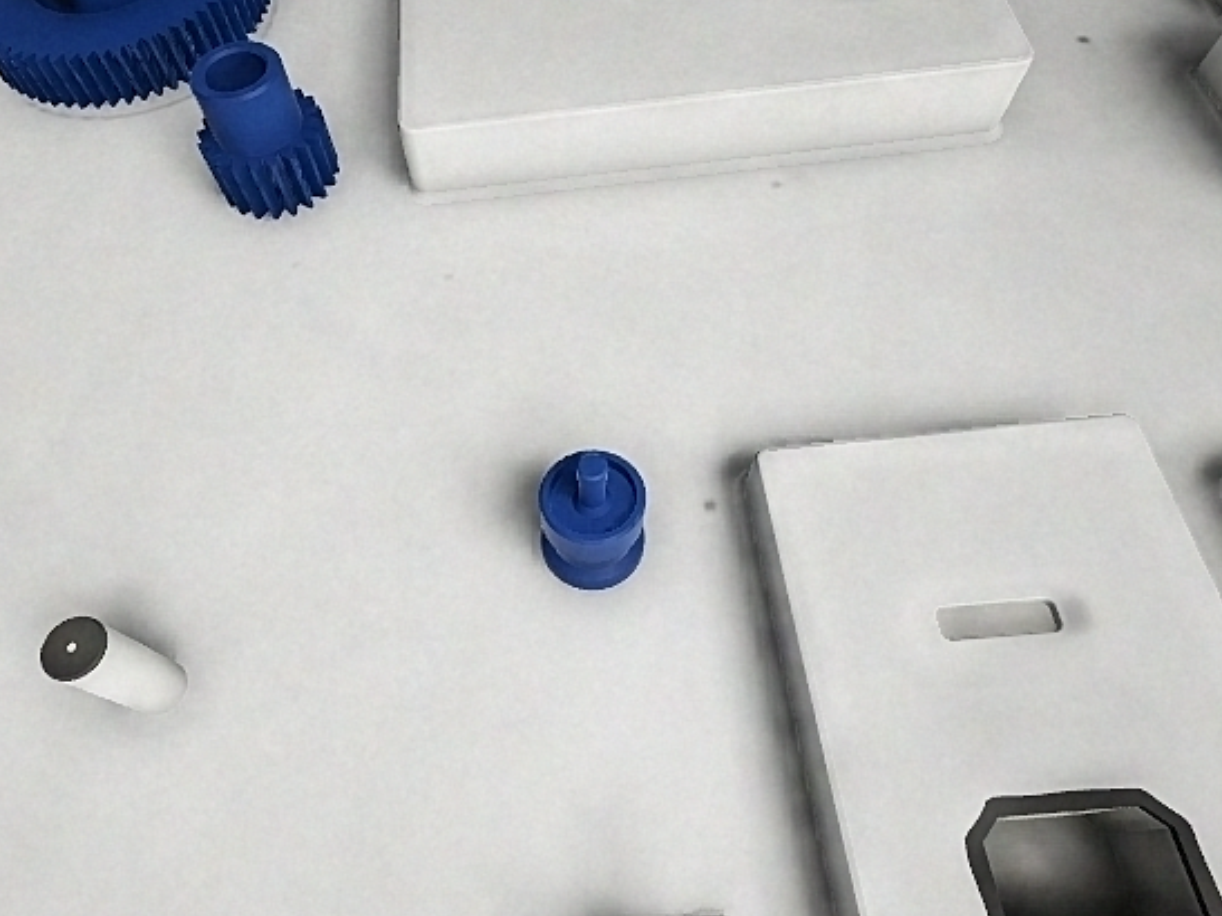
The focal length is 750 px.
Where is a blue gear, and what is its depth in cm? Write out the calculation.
Pixel: (258, 170)
Endpoints: (203, 158), (314, 102)
Span in pixels = sqrt((314 - 203)^2 + (158 - 102)^2) = 124 px
Actual span ≈ 2.3 cm
Distance from the camera = focal length * actual span / span in pixels = 750 * 2.3 / 124 = 13.9 cm
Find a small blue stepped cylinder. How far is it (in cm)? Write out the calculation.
Pixel: (579, 499)
Endpoints: (541, 519), (643, 519)
Span in pixels = 643 - 541 = 102 px
Actual span ≈ 1.3 cm
Distance from the camera = focal length * actual span / span in pixels = 750 * 1.3 / 102 = 9.6 cm
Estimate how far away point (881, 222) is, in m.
0.13
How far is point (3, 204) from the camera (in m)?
0.15
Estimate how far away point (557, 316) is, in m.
0.12
